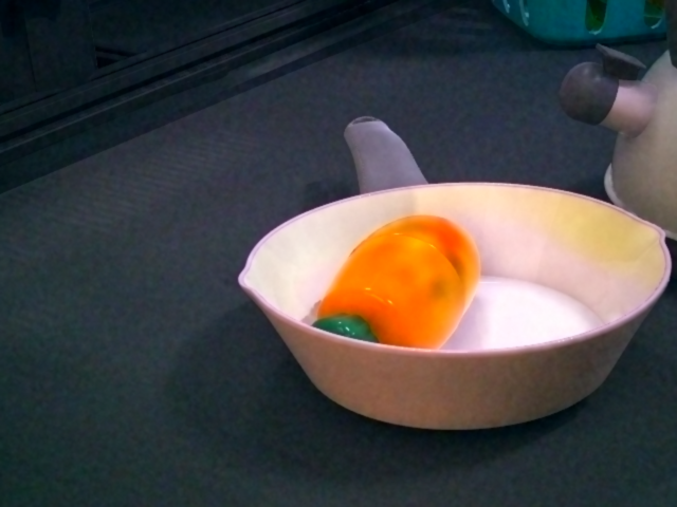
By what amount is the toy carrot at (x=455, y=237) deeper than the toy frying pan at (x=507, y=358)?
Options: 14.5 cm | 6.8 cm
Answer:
6.8 cm
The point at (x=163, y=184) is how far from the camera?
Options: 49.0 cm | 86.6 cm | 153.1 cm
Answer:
49.0 cm
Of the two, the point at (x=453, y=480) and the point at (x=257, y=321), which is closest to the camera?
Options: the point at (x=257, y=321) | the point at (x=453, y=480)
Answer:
the point at (x=453, y=480)
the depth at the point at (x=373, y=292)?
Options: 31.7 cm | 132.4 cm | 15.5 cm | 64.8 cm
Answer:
31.7 cm
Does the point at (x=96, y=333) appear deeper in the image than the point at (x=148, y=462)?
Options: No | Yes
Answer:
Yes
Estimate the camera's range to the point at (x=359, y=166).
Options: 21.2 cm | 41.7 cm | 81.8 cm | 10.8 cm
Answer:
41.7 cm
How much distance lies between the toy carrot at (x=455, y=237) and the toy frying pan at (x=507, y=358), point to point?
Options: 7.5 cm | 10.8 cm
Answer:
7.5 cm
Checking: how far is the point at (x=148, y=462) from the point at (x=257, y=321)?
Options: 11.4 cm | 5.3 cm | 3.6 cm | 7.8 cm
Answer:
7.8 cm
